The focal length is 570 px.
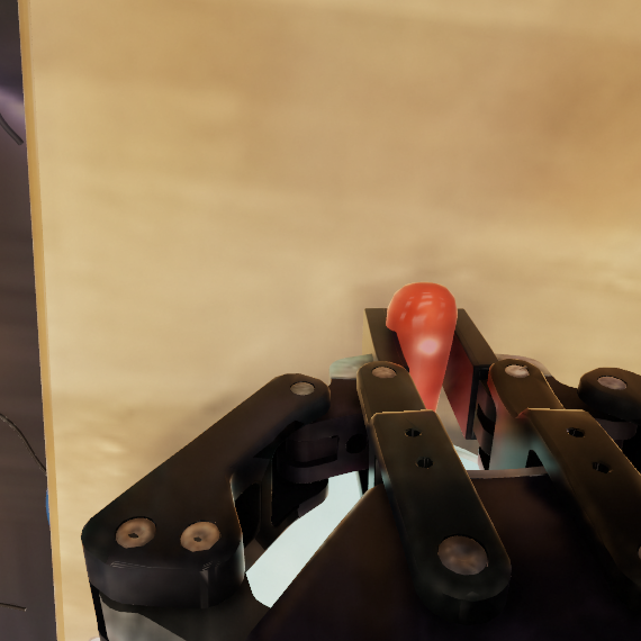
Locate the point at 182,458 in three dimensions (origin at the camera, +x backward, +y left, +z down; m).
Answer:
(-0.098, 0.024, 0.024)

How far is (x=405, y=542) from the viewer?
80 mm

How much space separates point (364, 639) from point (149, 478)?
0.04 meters

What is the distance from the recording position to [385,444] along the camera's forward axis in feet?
0.31

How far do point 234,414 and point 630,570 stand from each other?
0.07 m

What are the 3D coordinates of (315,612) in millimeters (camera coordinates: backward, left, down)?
(-73, 1, 37)

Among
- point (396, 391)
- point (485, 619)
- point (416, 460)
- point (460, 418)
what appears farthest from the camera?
point (460, 418)

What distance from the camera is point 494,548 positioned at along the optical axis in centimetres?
7.5

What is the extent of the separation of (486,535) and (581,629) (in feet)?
0.05

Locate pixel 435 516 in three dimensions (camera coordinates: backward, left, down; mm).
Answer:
(-80, -16, 27)

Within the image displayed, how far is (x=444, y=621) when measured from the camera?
71 millimetres

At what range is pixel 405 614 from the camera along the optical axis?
0.07m

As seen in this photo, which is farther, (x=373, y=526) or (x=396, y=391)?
(x=396, y=391)

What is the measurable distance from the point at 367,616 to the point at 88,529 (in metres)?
0.04

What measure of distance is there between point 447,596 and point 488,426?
69 mm

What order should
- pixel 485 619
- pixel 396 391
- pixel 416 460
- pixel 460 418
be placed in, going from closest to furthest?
pixel 485 619 < pixel 416 460 < pixel 396 391 < pixel 460 418

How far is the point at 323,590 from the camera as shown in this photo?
7.6cm

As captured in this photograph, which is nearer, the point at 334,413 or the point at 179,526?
the point at 179,526

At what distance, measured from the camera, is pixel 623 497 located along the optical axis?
0.08 meters

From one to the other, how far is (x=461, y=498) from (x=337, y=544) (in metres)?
0.02

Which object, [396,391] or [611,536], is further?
[396,391]

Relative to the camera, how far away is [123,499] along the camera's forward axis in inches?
3.49

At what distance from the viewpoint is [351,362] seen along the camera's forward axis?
5.64 inches
